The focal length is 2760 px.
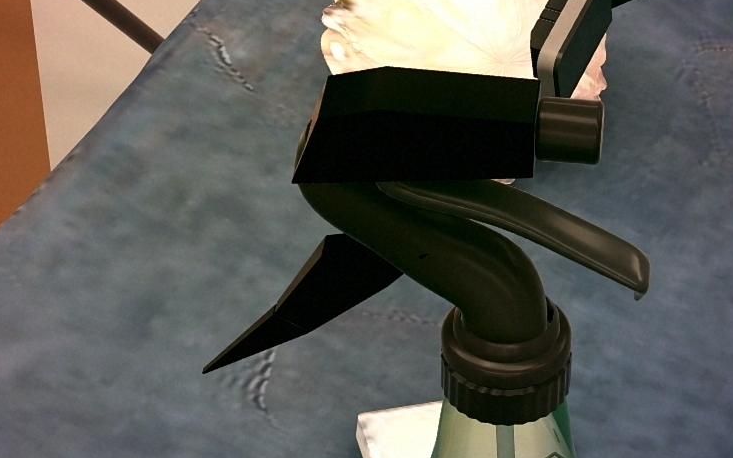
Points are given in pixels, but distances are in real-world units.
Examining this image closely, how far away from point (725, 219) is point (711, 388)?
0.10 meters

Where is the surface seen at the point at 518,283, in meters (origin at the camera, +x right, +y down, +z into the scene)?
(0.037, 0.013, 0.664)

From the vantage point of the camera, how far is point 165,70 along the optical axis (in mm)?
1226

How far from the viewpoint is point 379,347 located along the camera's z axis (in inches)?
42.76

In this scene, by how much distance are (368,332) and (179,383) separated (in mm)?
79

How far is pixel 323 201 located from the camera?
65.0 centimetres

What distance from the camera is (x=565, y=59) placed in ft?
2.58

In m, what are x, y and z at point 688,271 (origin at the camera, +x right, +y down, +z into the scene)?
(0.130, 0.017, 1.117)

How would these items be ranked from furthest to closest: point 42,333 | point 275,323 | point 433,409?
point 42,333 → point 433,409 → point 275,323

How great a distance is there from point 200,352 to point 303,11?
0.754 ft

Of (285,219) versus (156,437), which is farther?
(285,219)

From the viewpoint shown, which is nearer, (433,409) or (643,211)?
(433,409)

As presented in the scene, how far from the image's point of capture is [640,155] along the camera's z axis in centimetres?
117.4

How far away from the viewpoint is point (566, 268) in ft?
3.67

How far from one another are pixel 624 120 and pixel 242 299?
0.20 m

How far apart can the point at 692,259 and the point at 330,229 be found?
149mm

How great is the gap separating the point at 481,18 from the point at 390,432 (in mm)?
196

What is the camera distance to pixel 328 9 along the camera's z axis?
114.4 cm

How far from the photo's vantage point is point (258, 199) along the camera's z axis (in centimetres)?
115.7

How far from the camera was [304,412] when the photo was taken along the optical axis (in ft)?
3.48

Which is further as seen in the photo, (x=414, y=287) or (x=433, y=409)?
(x=414, y=287)

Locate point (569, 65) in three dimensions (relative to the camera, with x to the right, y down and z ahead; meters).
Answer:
(0.058, -0.047, 0.790)

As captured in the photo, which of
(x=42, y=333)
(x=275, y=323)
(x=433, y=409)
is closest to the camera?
(x=275, y=323)
